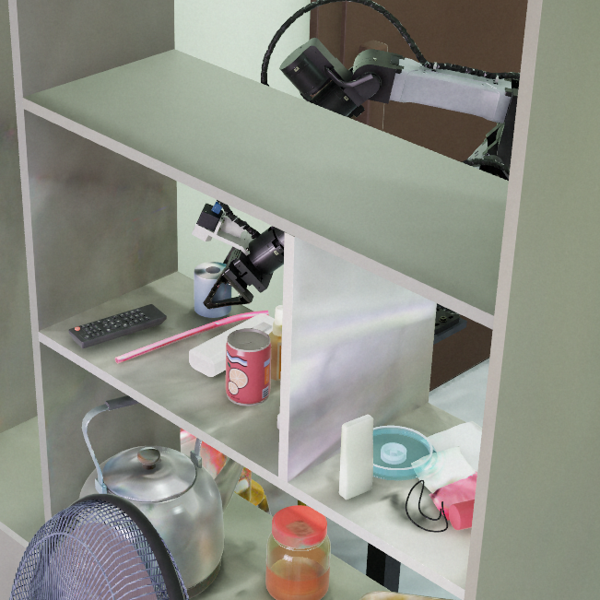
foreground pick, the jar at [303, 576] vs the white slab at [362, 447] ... the white slab
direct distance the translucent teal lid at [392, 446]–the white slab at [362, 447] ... 0.12 meters
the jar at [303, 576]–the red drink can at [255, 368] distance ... 0.41 meters
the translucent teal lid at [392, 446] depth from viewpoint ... 2.11 meters
